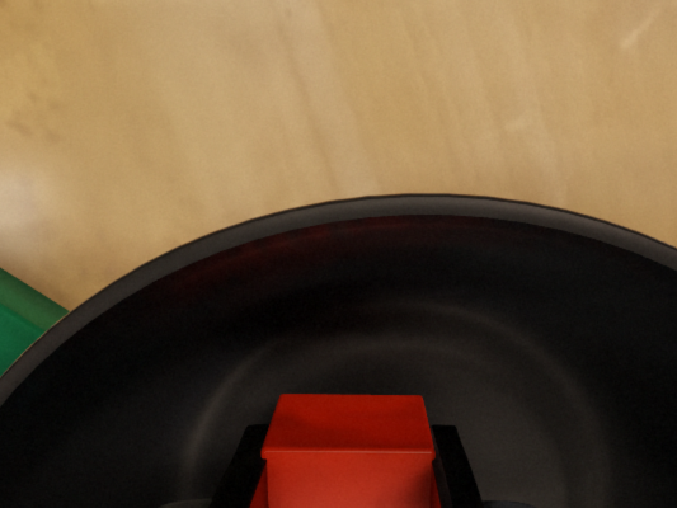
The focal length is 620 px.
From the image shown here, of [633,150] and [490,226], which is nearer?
[490,226]

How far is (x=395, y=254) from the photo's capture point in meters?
0.131

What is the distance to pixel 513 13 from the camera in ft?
0.466

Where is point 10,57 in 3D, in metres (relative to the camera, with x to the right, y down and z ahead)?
(-0.077, -0.046, 0.149)

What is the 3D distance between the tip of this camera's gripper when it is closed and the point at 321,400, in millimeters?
16

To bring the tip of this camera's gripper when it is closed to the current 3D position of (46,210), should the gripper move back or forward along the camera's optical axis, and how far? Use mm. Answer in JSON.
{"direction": "forward", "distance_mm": 18}

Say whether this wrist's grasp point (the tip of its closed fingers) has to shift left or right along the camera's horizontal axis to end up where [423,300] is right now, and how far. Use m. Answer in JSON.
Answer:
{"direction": "right", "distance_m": 0.018}

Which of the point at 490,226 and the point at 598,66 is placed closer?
the point at 490,226

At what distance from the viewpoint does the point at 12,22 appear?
5.82 inches

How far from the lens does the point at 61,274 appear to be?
6.19 inches

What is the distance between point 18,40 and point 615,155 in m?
0.143

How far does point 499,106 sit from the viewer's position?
0.146 metres

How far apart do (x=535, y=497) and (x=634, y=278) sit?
82 mm

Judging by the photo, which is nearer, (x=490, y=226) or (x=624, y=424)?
(x=490, y=226)

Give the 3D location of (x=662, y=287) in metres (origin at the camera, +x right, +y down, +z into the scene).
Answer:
(0.051, 0.005, 0.096)

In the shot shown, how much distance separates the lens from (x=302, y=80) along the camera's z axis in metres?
0.147

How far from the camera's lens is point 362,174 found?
5.89 inches

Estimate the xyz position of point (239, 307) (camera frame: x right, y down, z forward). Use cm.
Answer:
(-2.2, 1.2, 13.9)

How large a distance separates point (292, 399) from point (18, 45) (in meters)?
0.104

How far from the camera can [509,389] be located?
153mm

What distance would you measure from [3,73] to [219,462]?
0.355ft

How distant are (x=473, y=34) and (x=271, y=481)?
0.107m

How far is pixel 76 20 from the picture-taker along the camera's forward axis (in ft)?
0.482

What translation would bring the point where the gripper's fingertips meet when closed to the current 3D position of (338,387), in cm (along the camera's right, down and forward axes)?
(-0.3, -1.4, 1.8)
